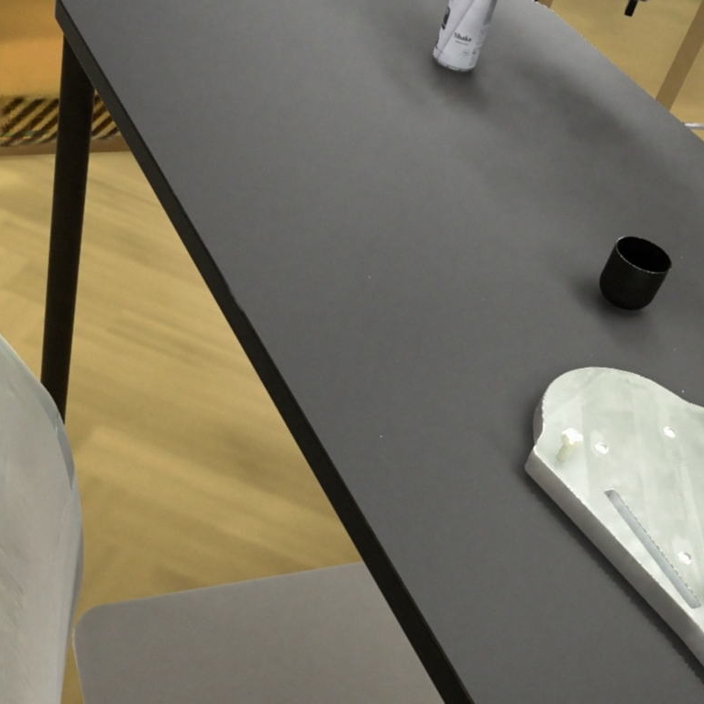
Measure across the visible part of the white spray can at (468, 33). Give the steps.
Real span ~ 5.2 cm
Opposite edges: (441, 24), (483, 38)
Span in the image = sqrt((483 - 441)**2 + (38 - 24)**2) = 44 px
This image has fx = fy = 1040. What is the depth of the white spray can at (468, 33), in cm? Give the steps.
Depth = focal length * real span / span in the image = 1040 * 5.2 / 44 = 122.9 cm
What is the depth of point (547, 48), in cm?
135.3
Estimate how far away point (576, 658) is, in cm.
64.3
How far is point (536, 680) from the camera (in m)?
0.624
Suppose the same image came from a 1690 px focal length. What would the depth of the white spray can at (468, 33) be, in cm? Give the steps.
Depth = focal length * real span / span in the image = 1690 * 5.2 / 44 = 199.7 cm
